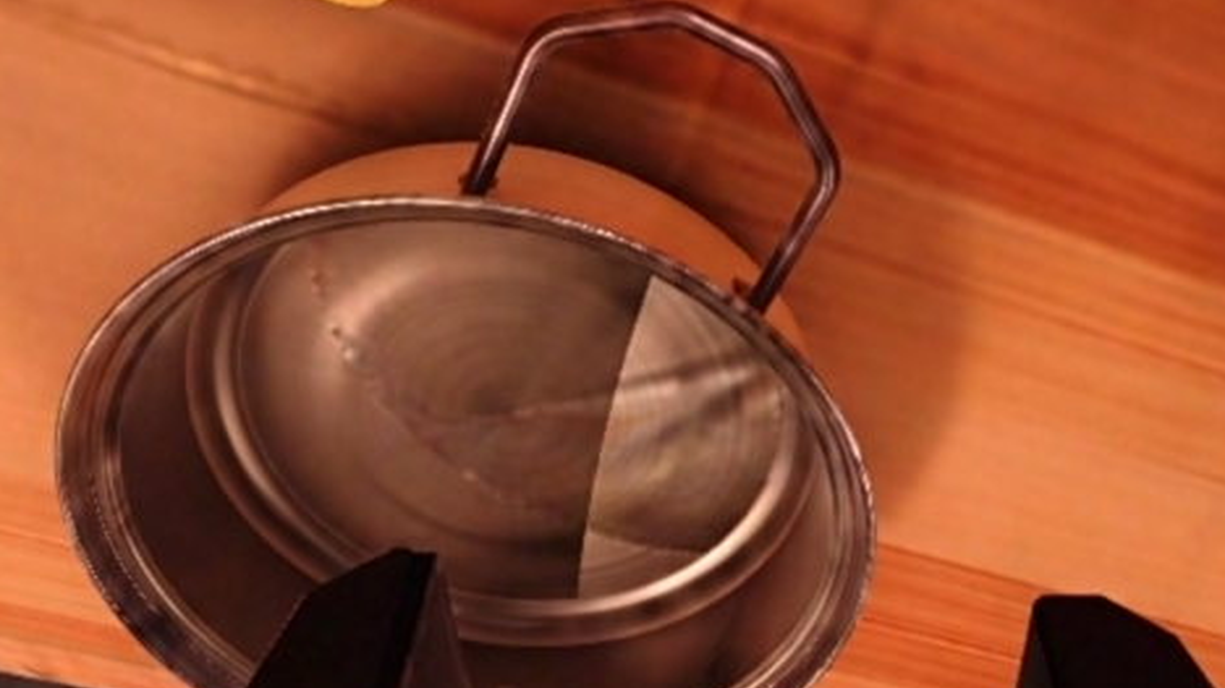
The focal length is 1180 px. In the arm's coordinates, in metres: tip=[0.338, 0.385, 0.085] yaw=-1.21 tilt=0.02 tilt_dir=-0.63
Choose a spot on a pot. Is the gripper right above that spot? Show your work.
Pot: at (291, 388)
Where the gripper would land: (743, 309)
Error right in the picture ~ -0.064 m
Error up in the picture ~ -0.013 m
Picture right, in the arm's axes = (cos(yaw), sin(yaw)) = (cos(-1.21), sin(-1.21)) = (0.353, -0.936)
Picture up, in the arm's axes = (-sin(yaw), cos(yaw)) = (0.936, 0.353)
Move = error right * picture right + error up * picture up = -0.064 * (0.353, -0.936) + (-0.013) * (0.936, 0.353) = (-0.035, 0.055) m
New position = tip + move = (0.338, 0.385) + (-0.035, 0.055) = (0.303, 0.440) m
Length of the move = sqrt((-0.035)**2 + 0.055**2) = 0.065 m
Lined up (within 0.02 m)? 0.065 >= 0.02, so no
